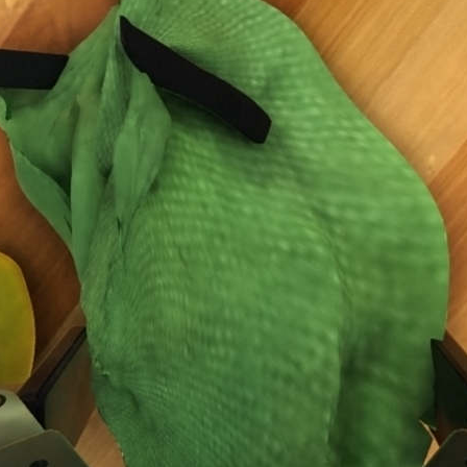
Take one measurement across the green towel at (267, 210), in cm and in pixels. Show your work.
True size ≈ 8.7 cm
Edges: (81, 287), (402, 155)
Size in pixels = √((402 − 81)² + (287 − 155)²) = 347 px
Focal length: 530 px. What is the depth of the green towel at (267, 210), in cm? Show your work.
Distance from the camera = focal length × true size / size in pixels = 530 × 8.7 / 347 = 13.3 cm
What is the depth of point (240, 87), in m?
0.134
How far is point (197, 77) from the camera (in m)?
0.118
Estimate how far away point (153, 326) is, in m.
0.109
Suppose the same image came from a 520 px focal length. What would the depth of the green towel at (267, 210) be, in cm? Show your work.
Distance from the camera = focal length × true size / size in pixels = 520 × 8.7 / 347 = 13.0 cm
